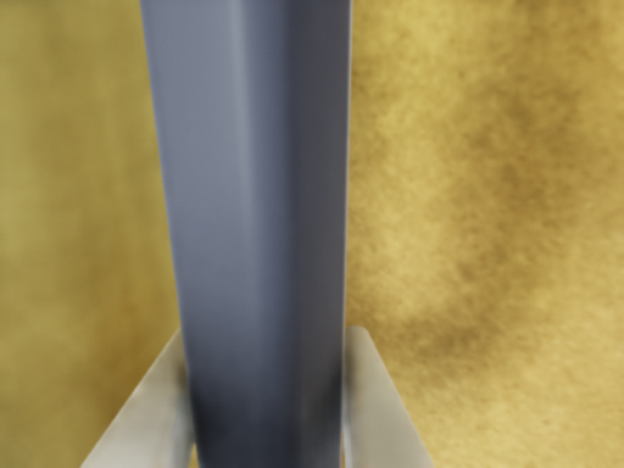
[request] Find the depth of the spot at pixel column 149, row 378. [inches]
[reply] 4.3 in.
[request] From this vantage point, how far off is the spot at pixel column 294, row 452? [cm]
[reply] 10.4 cm.
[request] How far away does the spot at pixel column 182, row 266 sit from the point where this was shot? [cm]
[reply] 9.4 cm.
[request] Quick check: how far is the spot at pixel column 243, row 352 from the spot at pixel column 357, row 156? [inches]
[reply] 6.1 in.
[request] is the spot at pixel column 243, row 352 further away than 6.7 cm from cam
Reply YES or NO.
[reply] YES.
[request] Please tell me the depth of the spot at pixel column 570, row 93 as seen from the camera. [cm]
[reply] 18.9 cm.
